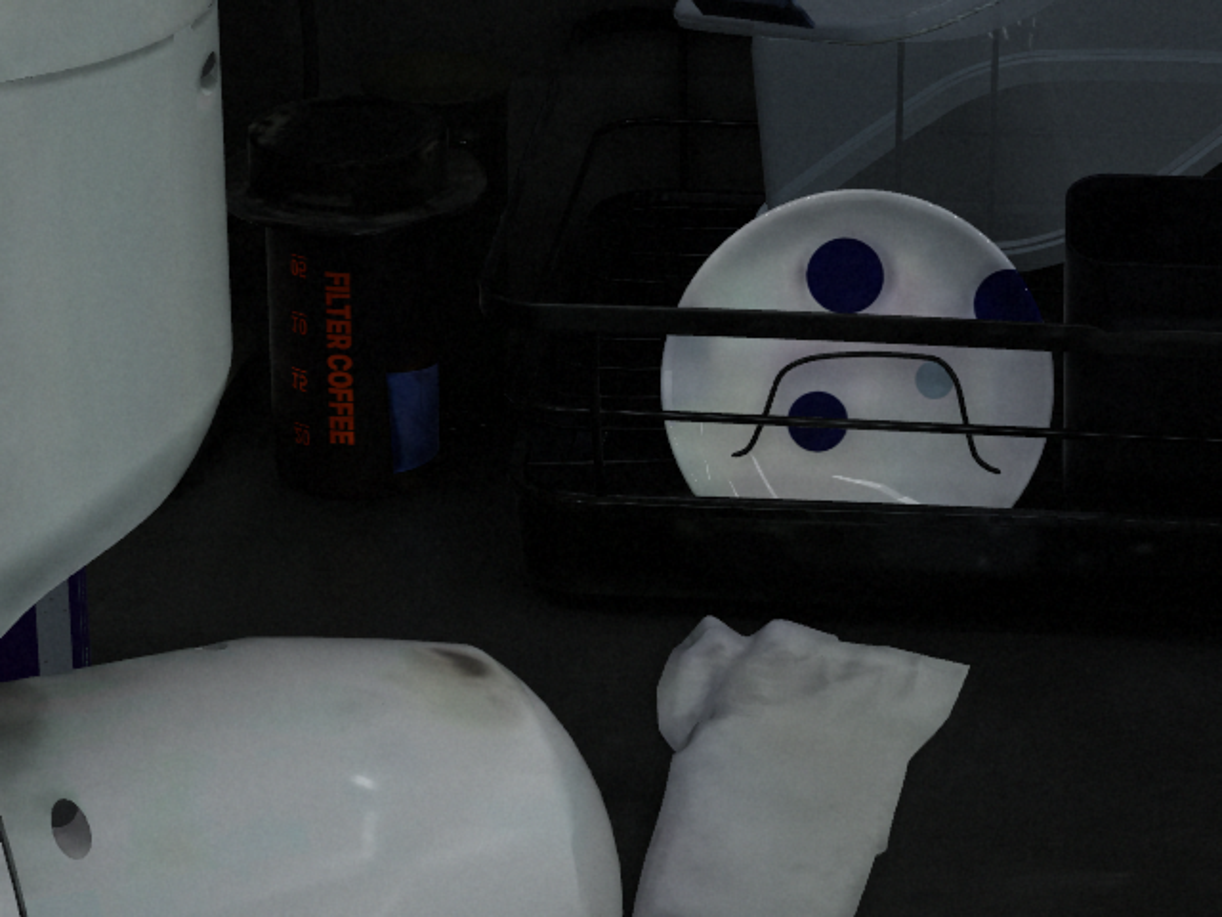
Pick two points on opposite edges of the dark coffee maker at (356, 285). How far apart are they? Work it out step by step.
True size ≈ 15.2 cm
Opposite edges: (356, 95), (356, 500)
Size in pixels = 500 − 95 = 405 px
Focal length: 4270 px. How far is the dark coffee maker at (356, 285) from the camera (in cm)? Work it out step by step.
Depth = focal length × true size / size in pixels = 4270 × 15.2 / 405 = 160.3 cm
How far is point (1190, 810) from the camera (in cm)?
139.5
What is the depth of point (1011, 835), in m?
1.380
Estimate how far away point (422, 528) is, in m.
1.584
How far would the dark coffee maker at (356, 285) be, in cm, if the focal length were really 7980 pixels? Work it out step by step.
Depth = focal length × true size / size in pixels = 7980 × 15.2 / 405 = 299.5 cm
